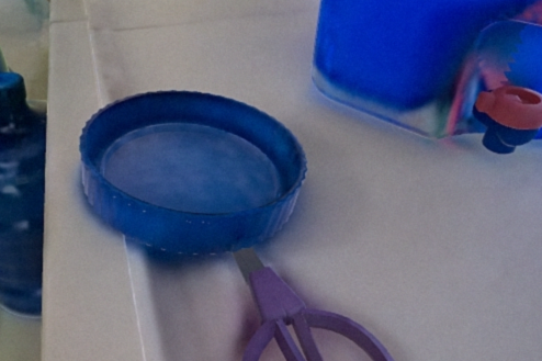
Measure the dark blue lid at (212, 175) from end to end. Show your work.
Actual span ~ 10.6 cm
Edge pixels: (81, 157), (300, 188)
Apparent span = sqrt((300 - 81)**2 + (188 - 157)**2) = 221 px
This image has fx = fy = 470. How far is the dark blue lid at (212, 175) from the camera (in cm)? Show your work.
Distance from the camera = focal length * actual span / apparent span = 470 * 10.6 / 221 = 22.5 cm
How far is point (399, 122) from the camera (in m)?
0.304
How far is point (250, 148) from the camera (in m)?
0.286
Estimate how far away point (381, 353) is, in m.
0.175
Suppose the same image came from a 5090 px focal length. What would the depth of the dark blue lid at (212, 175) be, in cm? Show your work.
Distance from the camera = focal length * actual span / apparent span = 5090 * 10.6 / 221 = 244.1 cm
